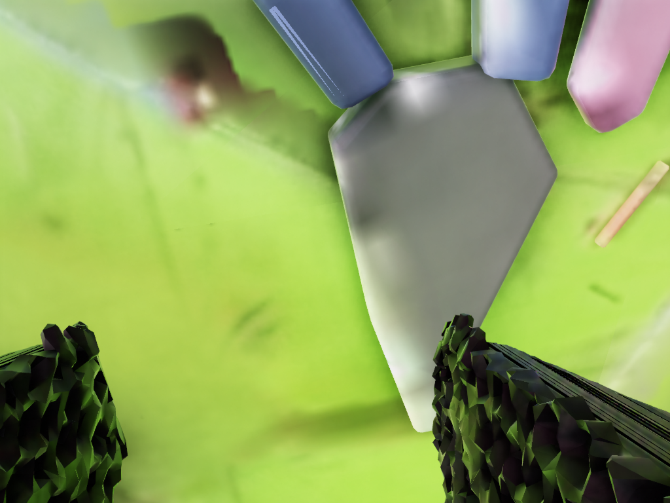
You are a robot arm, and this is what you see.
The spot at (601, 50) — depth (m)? 0.145 m
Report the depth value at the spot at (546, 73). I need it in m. 0.147 m
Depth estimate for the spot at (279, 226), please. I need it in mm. 177 mm
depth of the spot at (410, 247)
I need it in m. 0.165 m
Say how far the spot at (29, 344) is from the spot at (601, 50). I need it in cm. 15.1 cm
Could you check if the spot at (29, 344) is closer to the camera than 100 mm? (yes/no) No
